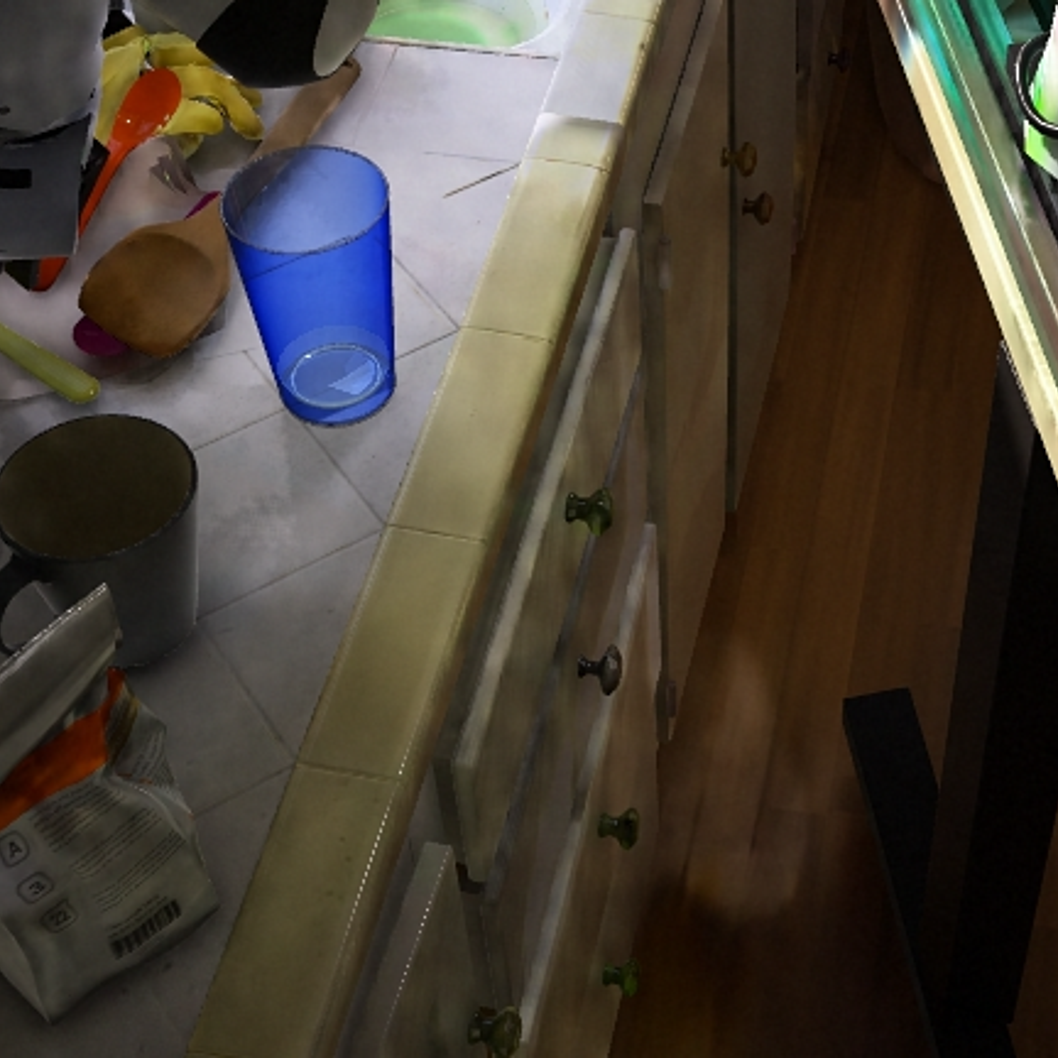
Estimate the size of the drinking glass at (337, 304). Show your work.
Physical size ≈ 15.0 cm
Opposite edges: (286, 147), (374, 414)
Apparent size = √((374 − 286)² + (414 − 147)²) = 281 px
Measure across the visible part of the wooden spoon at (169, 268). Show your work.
Physical size ≈ 6.8 cm
Opposite edges: (132, 231), (215, 314)
Apparent size = √((215 − 132)² + (314 − 231)²) = 117 px
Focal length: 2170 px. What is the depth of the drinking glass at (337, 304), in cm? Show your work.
Distance = focal length × physical size ÷ apparent size = 2170 × 15.0 ÷ 281 = 115.8 cm
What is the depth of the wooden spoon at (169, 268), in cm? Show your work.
Distance = focal length × physical size ÷ apparent size = 2170 × 6.8 ÷ 117 = 126.1 cm
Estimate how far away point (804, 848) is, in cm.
208.0
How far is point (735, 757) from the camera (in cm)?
215.2
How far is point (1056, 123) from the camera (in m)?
1.138
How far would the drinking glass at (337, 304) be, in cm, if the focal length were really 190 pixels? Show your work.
Distance = focal length × physical size ÷ apparent size = 190 × 15.0 ÷ 281 = 10.1 cm
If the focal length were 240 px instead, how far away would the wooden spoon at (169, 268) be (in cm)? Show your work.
Distance = focal length × physical size ÷ apparent size = 240 × 6.8 ÷ 117 = 13.9 cm
